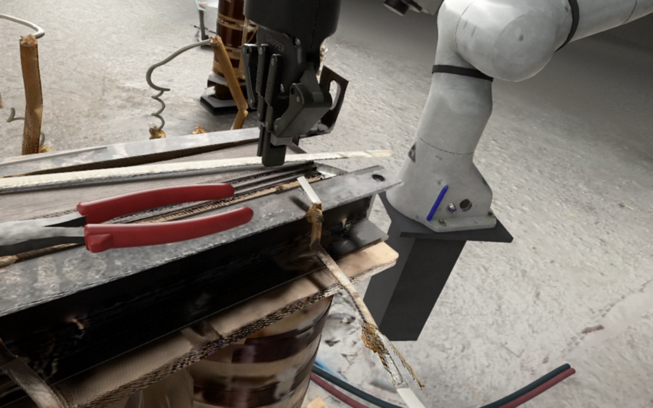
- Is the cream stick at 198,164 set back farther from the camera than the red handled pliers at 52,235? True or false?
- True
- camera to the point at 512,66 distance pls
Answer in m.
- About 0.577 m from the camera.
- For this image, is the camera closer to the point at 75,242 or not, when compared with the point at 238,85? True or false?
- True
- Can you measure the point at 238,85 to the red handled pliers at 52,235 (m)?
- About 0.287 m apart.
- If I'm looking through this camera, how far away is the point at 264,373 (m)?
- Looks like 0.466 m.
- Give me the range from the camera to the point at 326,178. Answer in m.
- The camera is 0.444 m from the point at 326,178.
